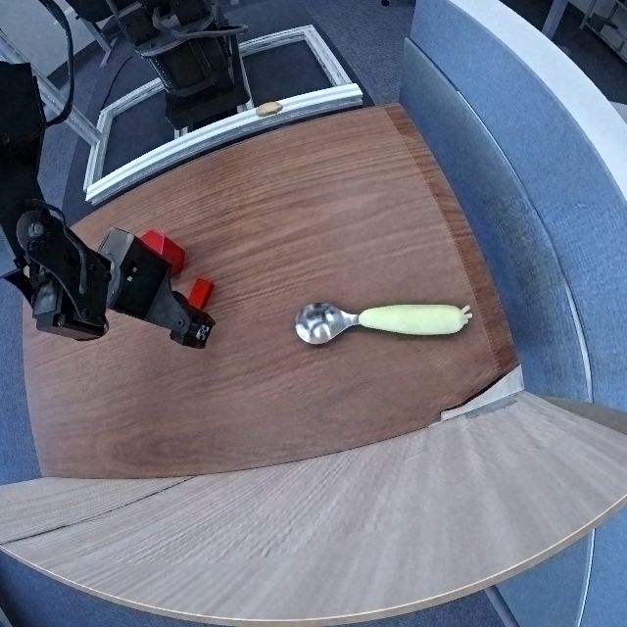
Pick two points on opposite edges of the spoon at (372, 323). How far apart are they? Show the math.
Physical size ≈ 14.3 cm
Edge pixels: (295, 323), (465, 323)
Size in the image = 465 − 295 = 170 px
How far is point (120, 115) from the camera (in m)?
0.390
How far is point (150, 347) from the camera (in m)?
0.275
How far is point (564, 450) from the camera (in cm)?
9.2
